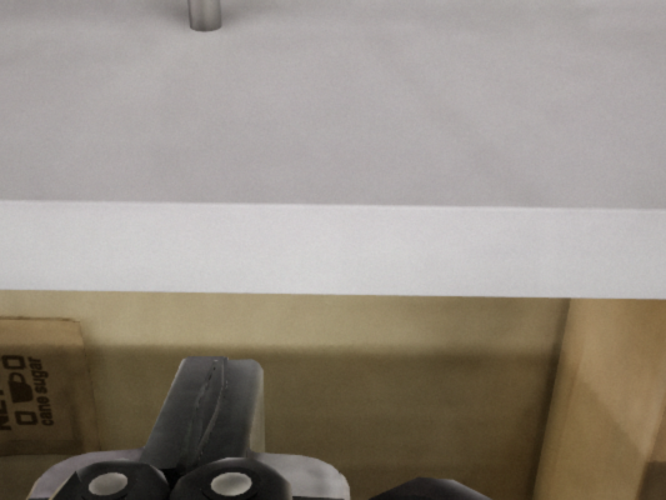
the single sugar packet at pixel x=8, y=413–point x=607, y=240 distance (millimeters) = 236
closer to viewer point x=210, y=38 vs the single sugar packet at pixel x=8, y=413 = point x=210, y=38
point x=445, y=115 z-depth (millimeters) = 184
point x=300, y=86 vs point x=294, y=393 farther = point x=294, y=393
